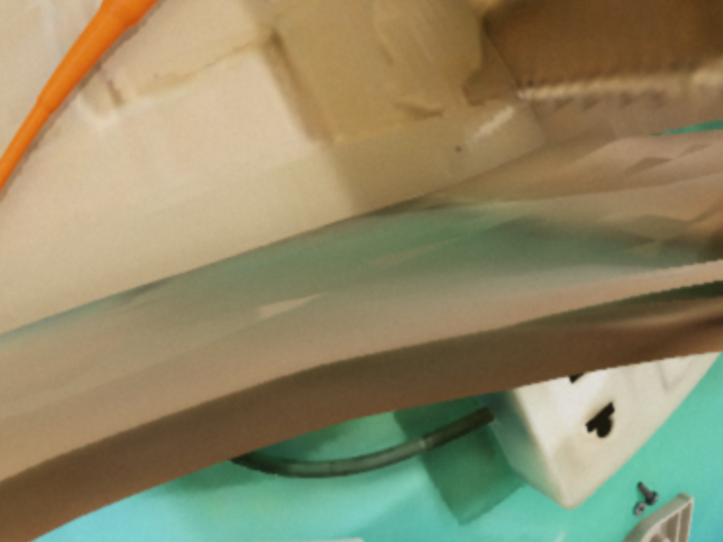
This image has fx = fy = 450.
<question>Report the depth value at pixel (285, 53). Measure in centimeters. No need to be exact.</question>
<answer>around 11 cm</answer>
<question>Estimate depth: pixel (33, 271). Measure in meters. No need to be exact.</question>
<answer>around 0.09 m</answer>
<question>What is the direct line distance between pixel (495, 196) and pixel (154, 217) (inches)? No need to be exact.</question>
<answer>around 3 in</answer>
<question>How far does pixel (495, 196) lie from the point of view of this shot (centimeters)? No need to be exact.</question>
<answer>around 9 cm</answer>
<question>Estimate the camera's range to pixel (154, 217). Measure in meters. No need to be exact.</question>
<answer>around 0.10 m</answer>
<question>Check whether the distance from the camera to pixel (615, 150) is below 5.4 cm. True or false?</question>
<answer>false</answer>
